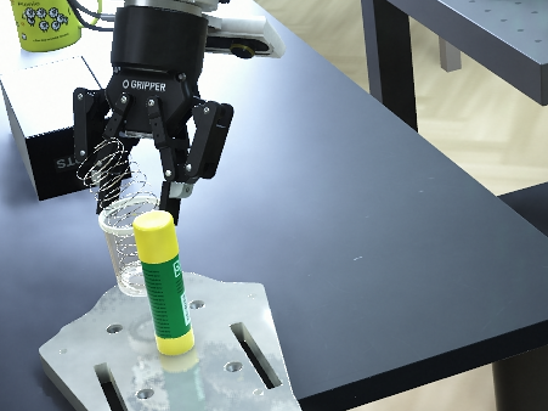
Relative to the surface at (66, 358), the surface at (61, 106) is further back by 32.8 centimeters.
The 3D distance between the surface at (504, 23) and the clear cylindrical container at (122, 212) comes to 62.1 centimeters.
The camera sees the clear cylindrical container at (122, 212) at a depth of 107.5 centimeters.
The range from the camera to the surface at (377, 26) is 213.5 centimeters.
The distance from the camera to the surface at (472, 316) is 105.1 centimeters.
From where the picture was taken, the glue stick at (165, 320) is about 100.4 centimeters away.
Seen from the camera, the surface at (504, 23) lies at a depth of 150.8 centimeters.
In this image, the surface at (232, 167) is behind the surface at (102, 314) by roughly 26.1 centimeters.
